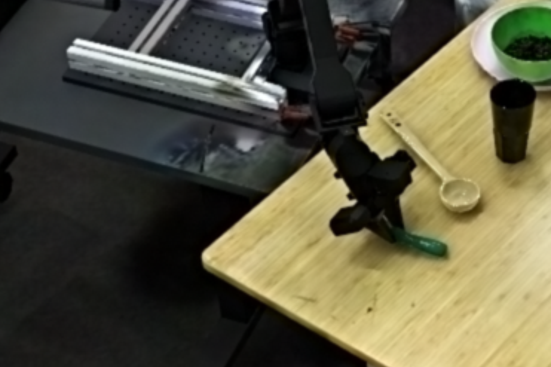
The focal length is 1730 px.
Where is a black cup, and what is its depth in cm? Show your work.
Position in the image: (507, 101)
Endpoints: (513, 78), (513, 163)
Span in pixels = 163 − 78 = 85 px
Real span ≈ 14.2 cm
Distance = focal length × real span / span in pixels = 1730 × 14.2 / 85 = 289.0 cm
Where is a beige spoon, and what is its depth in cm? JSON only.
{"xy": [452, 186], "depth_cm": 285.6}
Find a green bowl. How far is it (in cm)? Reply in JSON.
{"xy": [525, 26], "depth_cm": 309.6}
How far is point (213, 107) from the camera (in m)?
3.045
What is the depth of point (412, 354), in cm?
263.6
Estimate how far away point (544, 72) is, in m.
2.998
